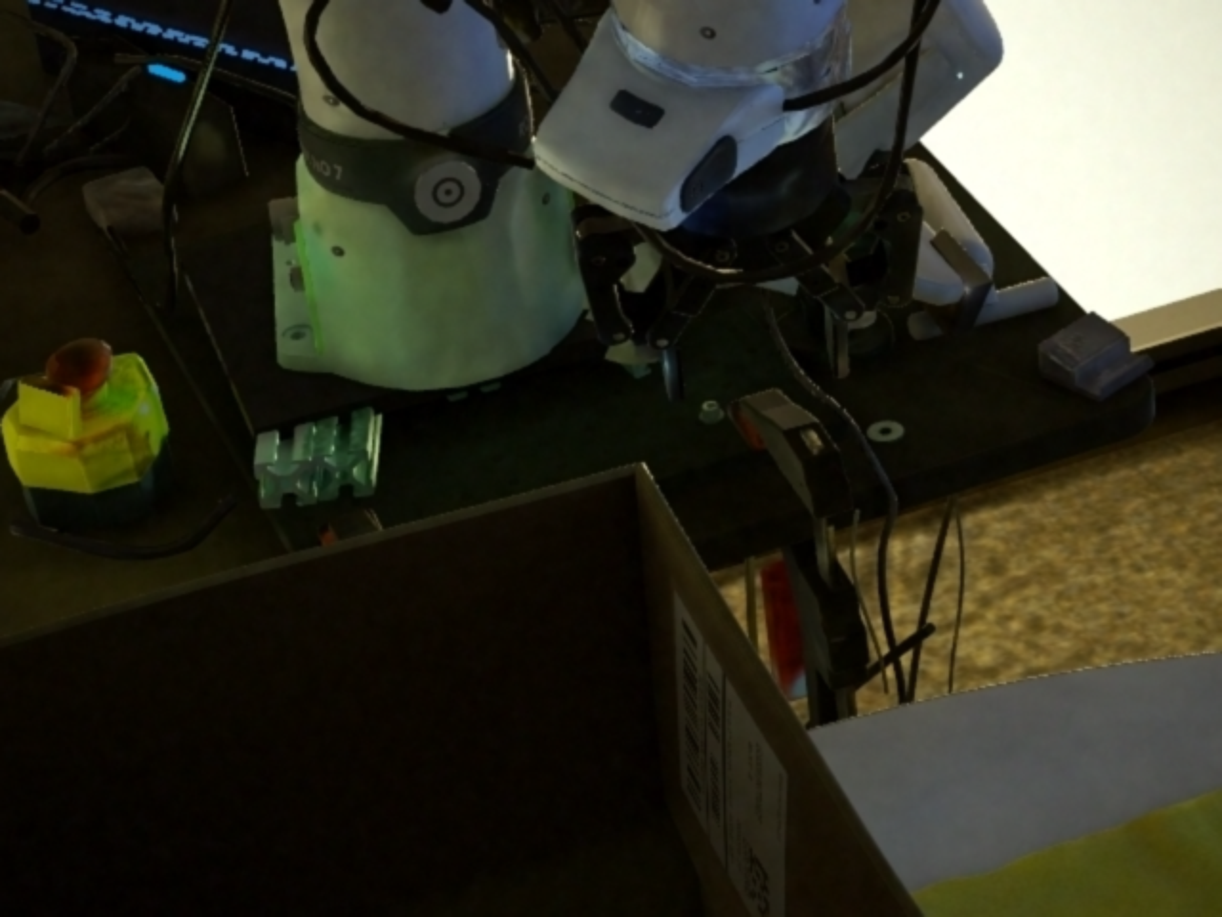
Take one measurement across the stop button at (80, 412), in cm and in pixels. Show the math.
Actual size ≈ 9.8 cm
Opposite edges: (62, 347), (112, 529)
Size in the image = √((112 - 62)² + (529 - 347)²) = 189 px
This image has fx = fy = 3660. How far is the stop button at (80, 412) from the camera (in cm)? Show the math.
Depth = focal length × actual size / size in the image = 3660 × 9.8 / 189 = 189.8 cm
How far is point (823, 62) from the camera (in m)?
1.362
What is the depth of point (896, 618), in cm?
311.0
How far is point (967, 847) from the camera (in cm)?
173.8
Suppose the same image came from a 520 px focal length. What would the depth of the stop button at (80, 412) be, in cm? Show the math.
Depth = focal length × actual size / size in the image = 520 × 9.8 / 189 = 27.0 cm
